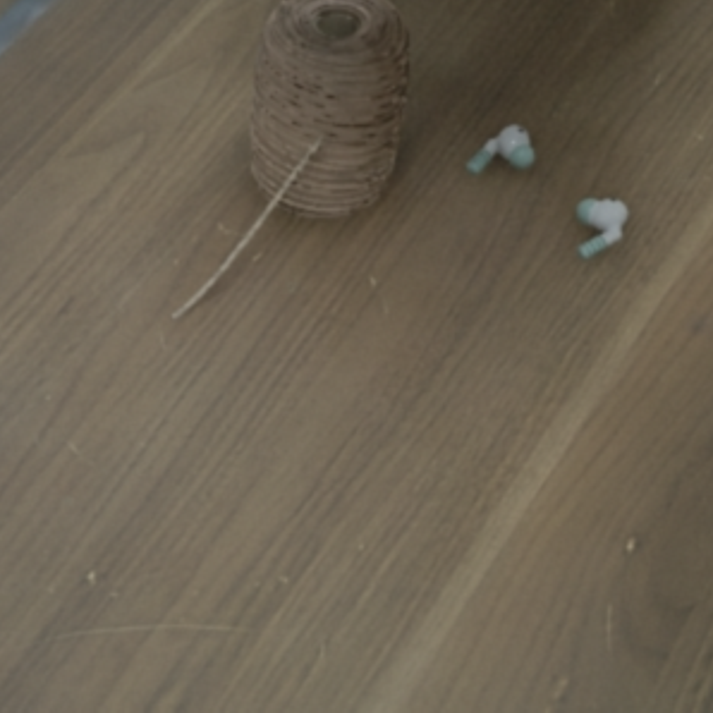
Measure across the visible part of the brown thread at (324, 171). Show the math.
Real size ≈ 6.3 cm
Opposite edges: (251, 148), (382, 190)
Size in pixels = √((382 - 251)² + (190 - 148)²) = 138 px
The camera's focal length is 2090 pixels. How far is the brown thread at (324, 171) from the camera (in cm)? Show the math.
Distance = focal length · real size / size in pixels = 2090 · 6.3 / 138 = 95.4 cm
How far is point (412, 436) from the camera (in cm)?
85.9
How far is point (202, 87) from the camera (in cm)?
101.3
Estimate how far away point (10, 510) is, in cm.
82.3
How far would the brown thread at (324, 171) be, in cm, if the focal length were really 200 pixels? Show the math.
Distance = focal length · real size / size in pixels = 200 · 6.3 / 138 = 9.1 cm
